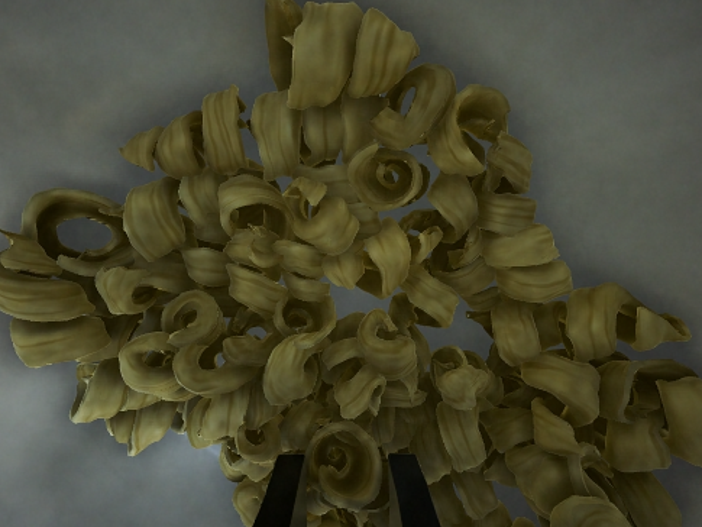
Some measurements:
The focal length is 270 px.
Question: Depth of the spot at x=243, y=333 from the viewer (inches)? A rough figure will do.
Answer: 3 inches

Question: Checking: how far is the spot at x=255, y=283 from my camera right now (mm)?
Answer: 73 millimeters

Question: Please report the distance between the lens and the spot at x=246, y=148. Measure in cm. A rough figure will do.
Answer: 8 centimeters

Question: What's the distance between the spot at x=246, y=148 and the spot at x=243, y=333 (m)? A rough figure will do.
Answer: 0.06 meters

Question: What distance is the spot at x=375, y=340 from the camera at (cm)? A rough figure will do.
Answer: 7 centimeters

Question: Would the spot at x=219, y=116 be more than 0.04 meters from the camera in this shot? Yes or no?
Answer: yes

